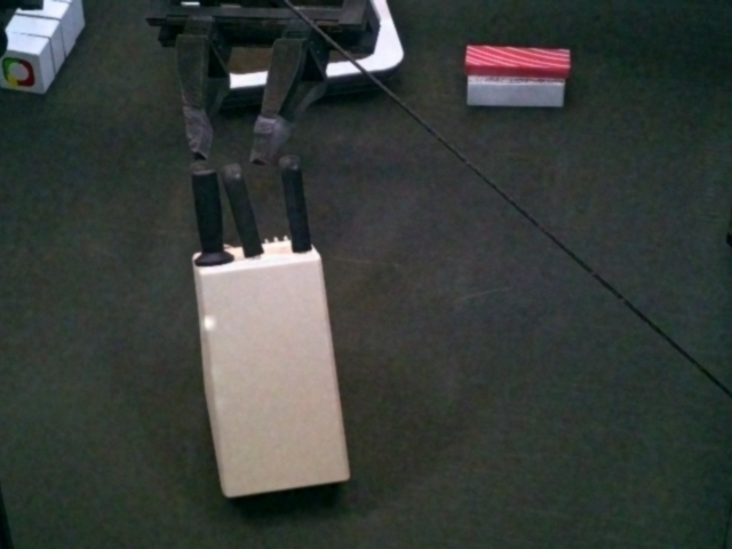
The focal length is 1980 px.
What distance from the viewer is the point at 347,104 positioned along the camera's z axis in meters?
1.461

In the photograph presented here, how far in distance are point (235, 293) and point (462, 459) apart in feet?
0.594

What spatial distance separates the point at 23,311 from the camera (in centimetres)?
130.1

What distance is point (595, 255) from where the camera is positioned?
133.2 centimetres

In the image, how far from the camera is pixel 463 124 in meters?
1.441

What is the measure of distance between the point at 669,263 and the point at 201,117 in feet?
1.080

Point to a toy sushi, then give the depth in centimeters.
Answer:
(516, 95), 144.8 centimeters

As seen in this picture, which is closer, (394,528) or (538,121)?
(394,528)

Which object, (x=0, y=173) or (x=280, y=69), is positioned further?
(x=0, y=173)

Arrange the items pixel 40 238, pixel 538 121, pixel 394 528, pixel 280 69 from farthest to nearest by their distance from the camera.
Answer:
pixel 538 121 → pixel 40 238 → pixel 280 69 → pixel 394 528

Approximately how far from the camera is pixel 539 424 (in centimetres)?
121.7

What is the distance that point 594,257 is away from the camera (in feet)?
4.365

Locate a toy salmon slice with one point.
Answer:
(540, 60)

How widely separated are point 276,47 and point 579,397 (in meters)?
0.289

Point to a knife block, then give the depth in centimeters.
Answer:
(270, 383), 113.8 centimeters

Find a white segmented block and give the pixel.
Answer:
(29, 24)

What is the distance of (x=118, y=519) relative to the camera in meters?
1.165

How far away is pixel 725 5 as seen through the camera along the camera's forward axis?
1547 millimetres

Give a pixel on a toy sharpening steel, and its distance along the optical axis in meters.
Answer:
(206,195), 1.125 meters

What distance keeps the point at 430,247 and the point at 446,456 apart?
0.192 meters

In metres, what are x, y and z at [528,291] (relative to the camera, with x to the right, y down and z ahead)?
(0.108, 0.011, 1.307)

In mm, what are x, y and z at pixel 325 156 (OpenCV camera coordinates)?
(-29, -85, 1416)
